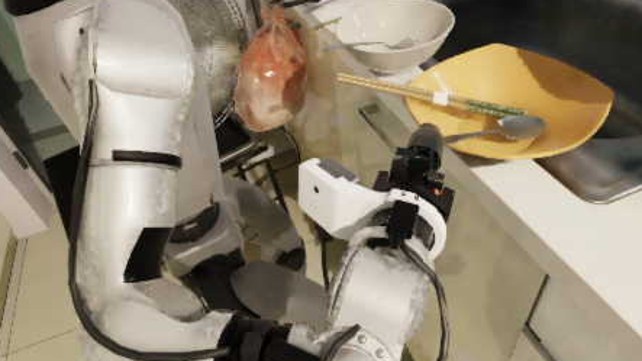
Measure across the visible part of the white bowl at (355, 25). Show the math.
Physical span ≈ 16.0 cm
Opposite edges: (336, 35), (447, 35)
Apparent span = 447 - 336 = 111 px
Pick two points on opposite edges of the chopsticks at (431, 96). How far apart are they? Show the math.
Physical span ≈ 21.3 cm
Opposite edges: (337, 77), (514, 114)
Apparent span = √((514 - 337)² + (114 - 77)²) = 181 px
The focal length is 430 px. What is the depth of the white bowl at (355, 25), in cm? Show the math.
Depth = focal length × physical span / apparent span = 430 × 16.0 / 111 = 62.0 cm
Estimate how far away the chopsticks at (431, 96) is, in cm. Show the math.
Depth = focal length × physical span / apparent span = 430 × 21.3 / 181 = 50.6 cm
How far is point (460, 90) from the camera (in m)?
0.546
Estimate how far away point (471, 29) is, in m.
0.904
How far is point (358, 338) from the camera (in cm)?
24.6
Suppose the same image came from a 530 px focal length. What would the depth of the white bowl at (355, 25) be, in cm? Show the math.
Depth = focal length × physical span / apparent span = 530 × 16.0 / 111 = 76.4 cm
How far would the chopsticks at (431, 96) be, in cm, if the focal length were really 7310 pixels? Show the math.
Depth = focal length × physical span / apparent span = 7310 × 21.3 / 181 = 860.2 cm
